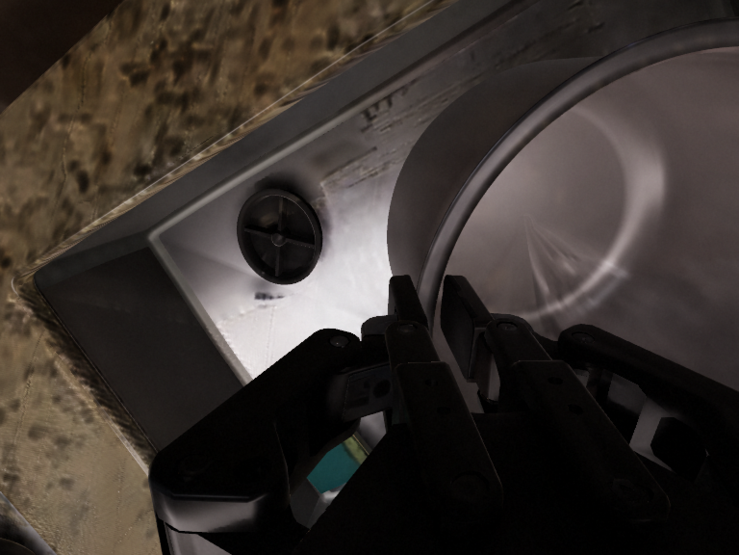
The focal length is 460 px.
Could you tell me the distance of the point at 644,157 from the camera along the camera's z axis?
0.929 feet

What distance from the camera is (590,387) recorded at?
122 millimetres

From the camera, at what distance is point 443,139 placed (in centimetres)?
21.1

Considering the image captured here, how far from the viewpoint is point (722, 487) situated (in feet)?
0.295

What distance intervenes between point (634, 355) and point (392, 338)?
6.0 centimetres

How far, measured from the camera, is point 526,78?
0.195 m

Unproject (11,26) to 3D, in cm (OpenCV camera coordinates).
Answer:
(-54.8, -38.3, 70.6)

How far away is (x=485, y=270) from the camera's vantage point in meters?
0.305

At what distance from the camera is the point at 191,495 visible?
0.075 meters

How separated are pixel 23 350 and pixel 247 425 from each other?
382 millimetres

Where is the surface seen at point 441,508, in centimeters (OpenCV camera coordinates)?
(1.1, 3.4, 6.8)

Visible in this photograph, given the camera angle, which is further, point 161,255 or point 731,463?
point 161,255

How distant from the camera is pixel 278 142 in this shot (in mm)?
387

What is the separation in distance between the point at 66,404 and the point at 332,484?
28.7cm

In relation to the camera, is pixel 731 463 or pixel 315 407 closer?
pixel 731 463

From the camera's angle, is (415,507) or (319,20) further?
(319,20)

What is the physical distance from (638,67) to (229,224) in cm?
38.8

